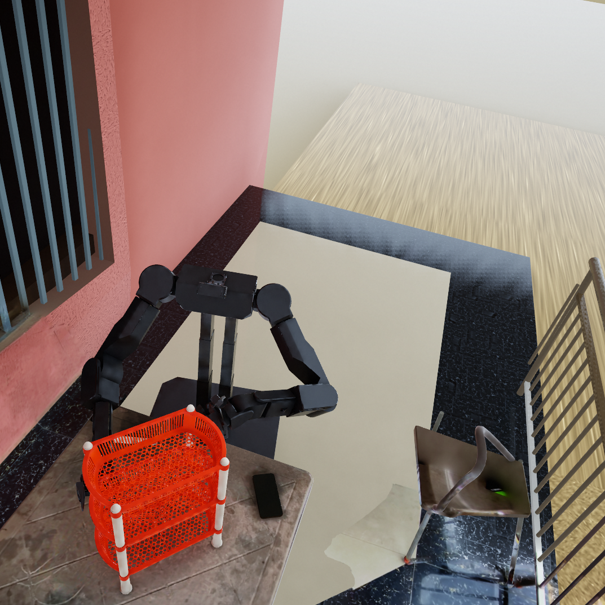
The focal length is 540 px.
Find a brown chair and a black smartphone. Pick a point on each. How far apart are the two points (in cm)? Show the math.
Brown chair: pixel (493, 477), depth ≈ 226.9 cm
Black smartphone: pixel (273, 505), depth ≈ 176.2 cm
Gap in the image plane ≈ 91.9 cm
Depth gap = 226.9 - 176.2 = 50.7 cm
Distance = sqrt(gap in the image plane^2 + depth gap^2) = sqrt(91.9^2 + 50.7^2) = 105.0 cm
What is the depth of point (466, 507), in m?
2.144
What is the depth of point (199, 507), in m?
1.460
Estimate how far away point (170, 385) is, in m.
2.708
